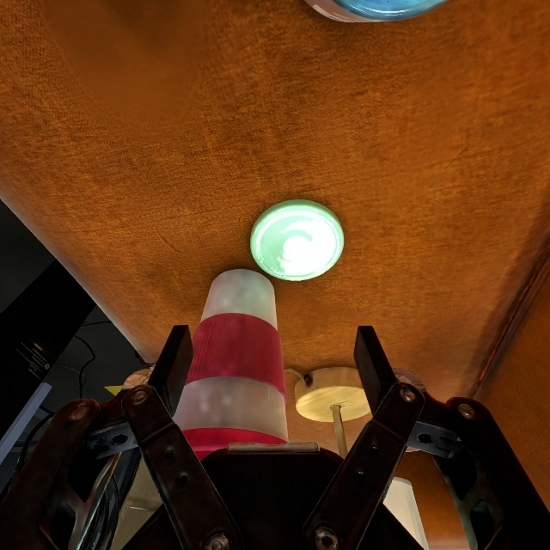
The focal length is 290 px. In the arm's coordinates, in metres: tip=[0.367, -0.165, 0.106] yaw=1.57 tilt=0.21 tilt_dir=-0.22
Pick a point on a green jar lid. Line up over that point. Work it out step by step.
Green jar lid: pixel (297, 251)
Spot straight below the gripper: (280, 222)
Gap right in the picture ≈ 0.017 m
Gap up in the picture ≈ -0.030 m
Picture right, in the arm's axes = (cos(yaw), sin(yaw)) = (cos(1.57), sin(1.57)) = (0.001, 1.000)
Picture up, in the arm's axes = (-sin(yaw), cos(yaw)) = (-1.000, 0.001)
Move = gap right × picture right + gap up × picture up = 0.017 × (0.001, 1.000) + (-0.030) × (-1.000, 0.001) = (0.030, 0.017) m
New position = tip + move = (0.367, -0.165) + (0.030, 0.017) = (0.397, -0.148) m
Length of the move = √(0.030² + 0.017²) = 0.034 m
Lined up already (within 0.02 m)? 0.034 ≥ 0.02, so no
